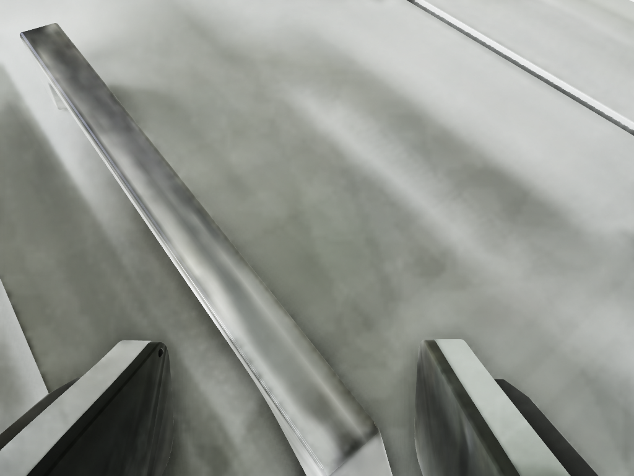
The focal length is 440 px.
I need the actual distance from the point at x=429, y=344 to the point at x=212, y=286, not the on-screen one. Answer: around 4.0 centimetres
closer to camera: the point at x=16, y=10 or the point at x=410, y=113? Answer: the point at x=410, y=113
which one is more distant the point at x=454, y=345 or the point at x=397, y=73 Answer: the point at x=397, y=73
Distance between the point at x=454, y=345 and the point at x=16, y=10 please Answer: around 22.2 centimetres
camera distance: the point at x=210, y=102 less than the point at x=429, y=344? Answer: no
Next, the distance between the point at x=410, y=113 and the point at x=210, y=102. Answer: around 7.2 centimetres
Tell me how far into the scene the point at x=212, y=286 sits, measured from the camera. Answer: around 8.1 centimetres
